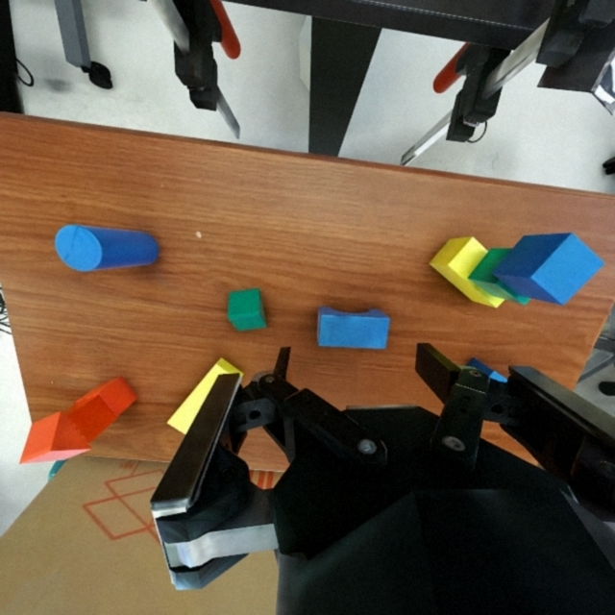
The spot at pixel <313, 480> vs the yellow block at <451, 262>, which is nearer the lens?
the spot at pixel <313, 480>
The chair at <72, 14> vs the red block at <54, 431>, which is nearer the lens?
the red block
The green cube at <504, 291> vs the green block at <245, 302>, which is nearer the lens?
the green cube
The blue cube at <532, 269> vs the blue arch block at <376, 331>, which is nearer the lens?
the blue cube
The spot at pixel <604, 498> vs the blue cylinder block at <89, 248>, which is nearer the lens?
the spot at pixel <604, 498>
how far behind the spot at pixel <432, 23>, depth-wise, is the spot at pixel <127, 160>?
3.0 cm
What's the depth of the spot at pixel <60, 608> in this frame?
18.9 cm
